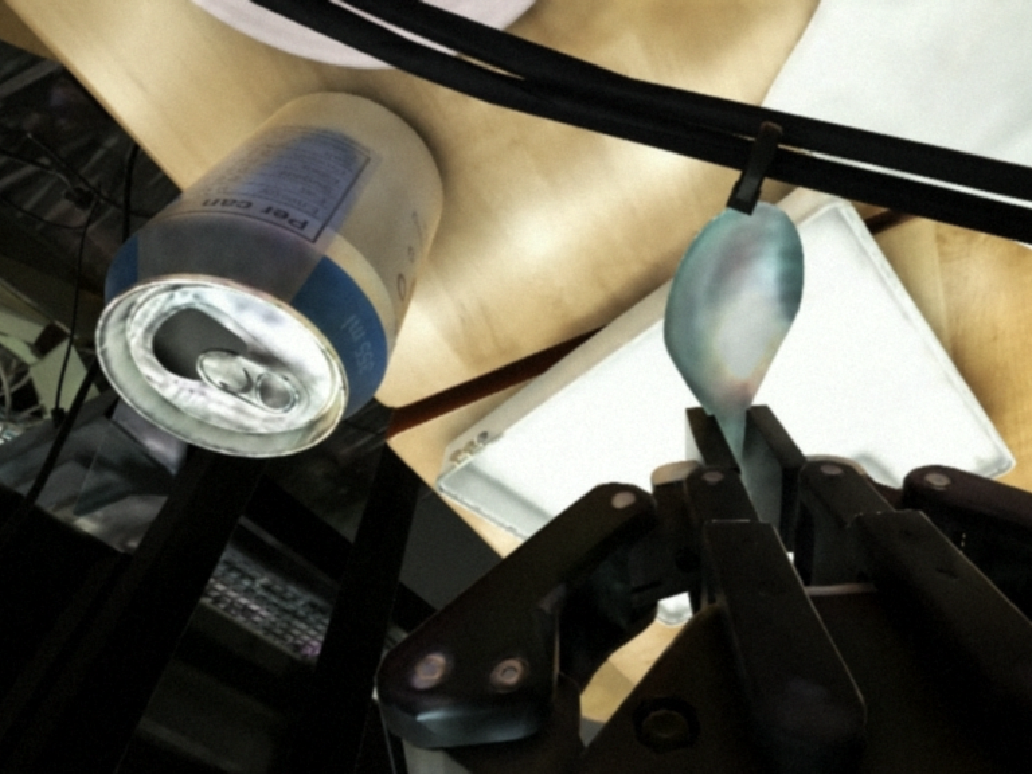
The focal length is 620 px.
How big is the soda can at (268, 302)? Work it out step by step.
Real size ~ 12.0 cm
Edges: (139, 413), (433, 161)
Apparent size = sqrt((433 - 139)**2 + (413 - 161)**2) = 387 px
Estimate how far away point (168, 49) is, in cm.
20.8
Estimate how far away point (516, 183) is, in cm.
24.4
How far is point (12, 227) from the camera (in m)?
1.181
